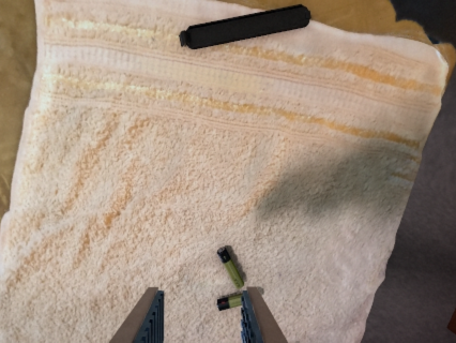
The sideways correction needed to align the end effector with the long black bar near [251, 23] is 39 mm right.
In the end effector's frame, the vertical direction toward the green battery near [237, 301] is down.
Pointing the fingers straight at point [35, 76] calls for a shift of 146 mm left and 148 mm up.
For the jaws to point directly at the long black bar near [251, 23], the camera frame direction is up.
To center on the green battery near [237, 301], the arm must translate right.
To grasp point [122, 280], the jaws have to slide left.
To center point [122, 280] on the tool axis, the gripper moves 84 mm left and 40 mm down.
